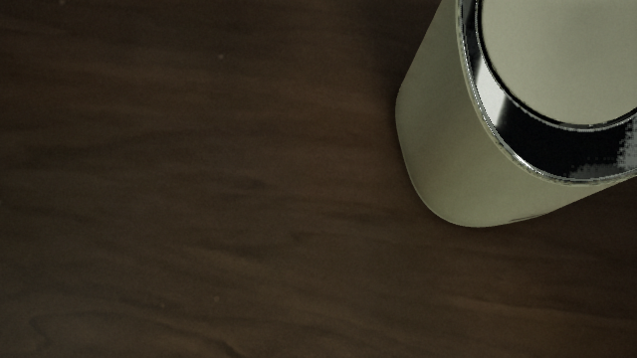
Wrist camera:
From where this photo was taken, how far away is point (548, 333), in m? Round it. 0.33 m
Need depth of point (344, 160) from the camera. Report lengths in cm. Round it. 36 cm
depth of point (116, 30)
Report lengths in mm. 375 mm
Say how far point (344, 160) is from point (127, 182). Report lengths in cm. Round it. 16 cm
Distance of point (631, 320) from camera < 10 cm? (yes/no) no
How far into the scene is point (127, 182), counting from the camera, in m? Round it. 0.35 m
